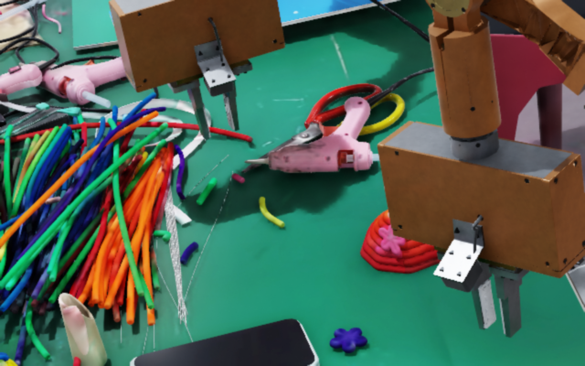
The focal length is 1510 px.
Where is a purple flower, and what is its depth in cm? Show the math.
Pixel: (345, 339)
Endpoints: (330, 341), (366, 339)
Apparent span = √((366 − 330)² + (341 − 339)²) = 36 px
Real span ≈ 3.2 cm
Distance from the camera = focal length × real span ÷ apparent span = 1510 × 3.2 ÷ 36 = 134.2 cm
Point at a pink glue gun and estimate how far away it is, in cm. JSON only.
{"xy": [66, 79], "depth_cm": 175.7}
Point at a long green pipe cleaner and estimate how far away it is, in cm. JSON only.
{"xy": [72, 207], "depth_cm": 145.0}
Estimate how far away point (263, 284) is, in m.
1.409
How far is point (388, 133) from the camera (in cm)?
161.9
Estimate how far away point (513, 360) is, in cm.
127.6
